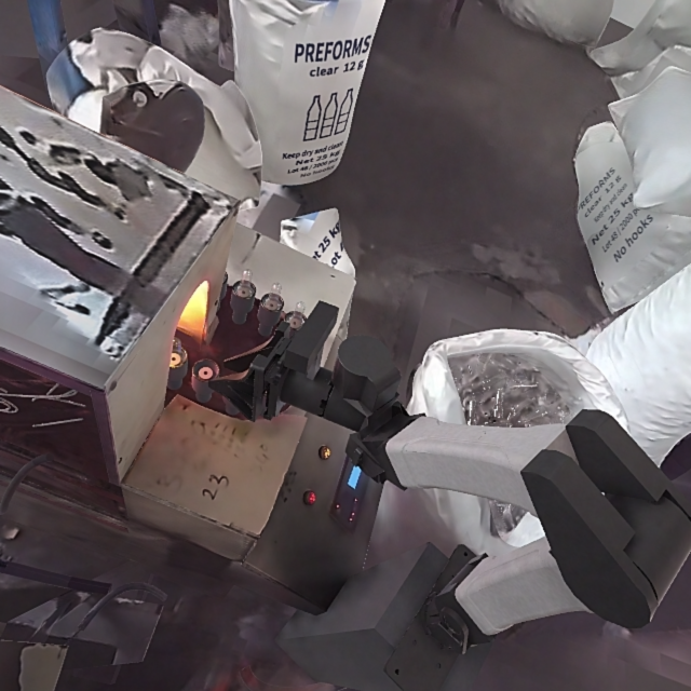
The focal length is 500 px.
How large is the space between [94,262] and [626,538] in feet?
1.66

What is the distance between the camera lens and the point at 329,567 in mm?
1008

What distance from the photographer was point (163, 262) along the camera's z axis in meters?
0.51

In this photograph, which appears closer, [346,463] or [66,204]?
[66,204]

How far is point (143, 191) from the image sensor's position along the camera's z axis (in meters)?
0.55

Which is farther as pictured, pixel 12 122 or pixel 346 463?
pixel 346 463

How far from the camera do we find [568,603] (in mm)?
408

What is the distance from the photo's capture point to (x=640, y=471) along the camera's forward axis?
36.4 cm

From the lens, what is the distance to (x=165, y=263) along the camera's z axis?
0.51m

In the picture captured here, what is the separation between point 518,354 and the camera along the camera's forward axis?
1175 millimetres

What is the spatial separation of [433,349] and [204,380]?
448 mm

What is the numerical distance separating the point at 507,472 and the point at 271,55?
1.67 metres

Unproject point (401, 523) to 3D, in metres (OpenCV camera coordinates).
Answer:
(0.120, 0.385, 1.074)

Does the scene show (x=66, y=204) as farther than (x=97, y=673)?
No

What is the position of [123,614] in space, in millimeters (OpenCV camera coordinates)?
(-375, 455, 838)

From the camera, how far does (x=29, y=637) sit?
74.4 cm

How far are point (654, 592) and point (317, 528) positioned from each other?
2.478 feet
